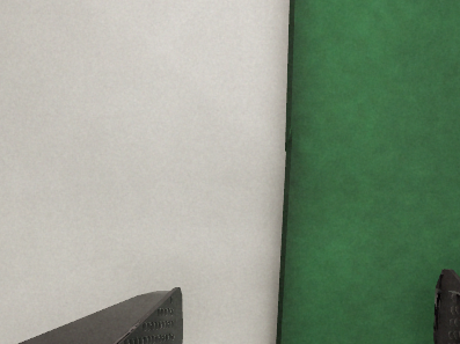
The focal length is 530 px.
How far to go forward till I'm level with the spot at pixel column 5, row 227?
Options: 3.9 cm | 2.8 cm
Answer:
3.9 cm
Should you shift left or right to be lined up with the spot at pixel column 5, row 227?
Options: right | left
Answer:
left
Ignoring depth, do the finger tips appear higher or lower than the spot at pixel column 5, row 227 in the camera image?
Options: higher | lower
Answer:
lower
